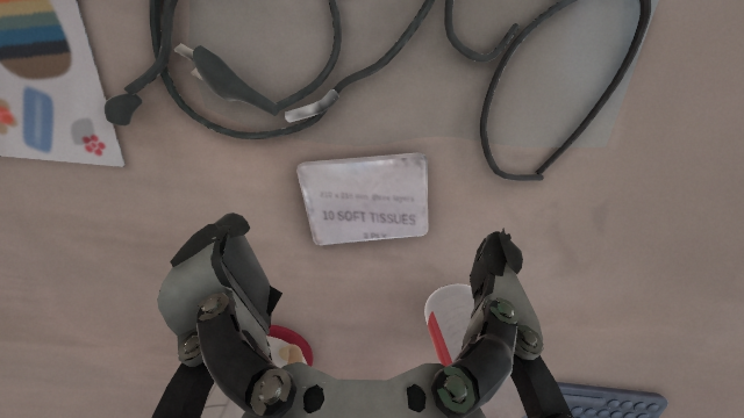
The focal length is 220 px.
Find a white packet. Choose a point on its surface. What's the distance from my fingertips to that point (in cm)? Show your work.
Where the fingertips would meet: at (368, 225), depth ~ 13.0 cm
White packet: at (360, 213), depth ~ 16.2 cm
Ahead = object depth - fingertip depth = 16.2 - 13.0 = 3.2 cm
Right of the fingertips ~ -0.7 cm
Down from the fingertips ~ -0.7 cm
Total distance = sqrt(ahead**2 + right**2 + down**2) = sqrt(3.2**2 + (-0.7)**2 + (-0.7)**2) = 3.3 cm
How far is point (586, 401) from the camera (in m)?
0.25
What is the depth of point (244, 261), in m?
0.09
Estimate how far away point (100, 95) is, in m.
0.15
